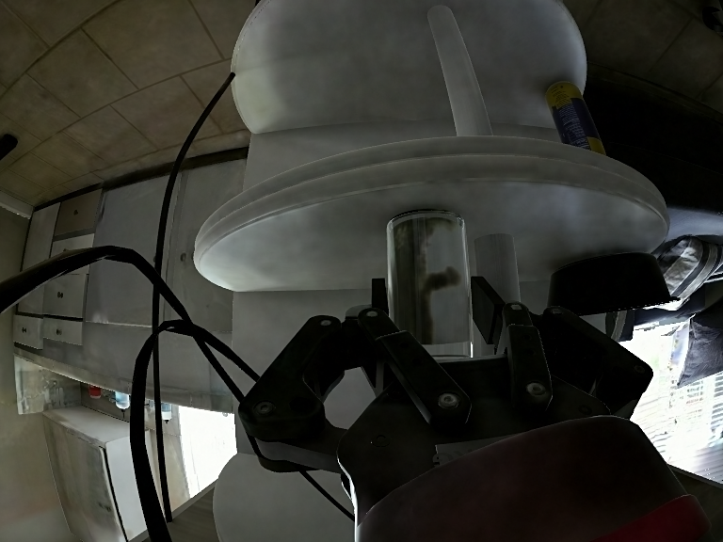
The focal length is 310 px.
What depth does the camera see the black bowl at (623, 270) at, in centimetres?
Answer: It's roughly 21.8cm from the lens.
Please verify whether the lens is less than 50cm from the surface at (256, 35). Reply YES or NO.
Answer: YES.
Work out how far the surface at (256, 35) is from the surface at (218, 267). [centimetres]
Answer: I get 27.0cm.
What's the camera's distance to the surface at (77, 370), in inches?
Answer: Estimated at 35.3in.
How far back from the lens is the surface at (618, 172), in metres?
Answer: Maybe 0.119m.
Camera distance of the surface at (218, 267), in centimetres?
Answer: I'd estimate 26.5cm.
